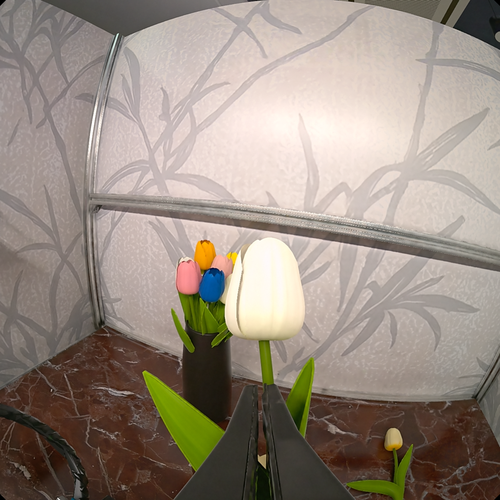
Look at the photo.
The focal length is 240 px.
With 10 centimetres more along my pointing direction, would I still be short of the blue tulip at (209, 287)? Reply YES or NO.

YES

Is the gripper's aim off the pink tulip at (186, 269) by no more than 4 centimetres? Reply YES or NO.

NO

What's the approach distance from the fingertips to the cream tulip at (393, 443)? Round it.

8 centimetres

The cream tulip at (393, 443) relative to the end effector axis, up/down, as seen from the wrist camera? Round it.

down: 34 centimetres

Identify whether the blue tulip at (209, 287) is left or right of the gripper in the image.

left

can u tell if the cream tulip at (393, 443) is left or right of gripper

right

By how much should the gripper move forward to bring its tips level with the pink tulip at (186, 269)? Round it.

20 centimetres

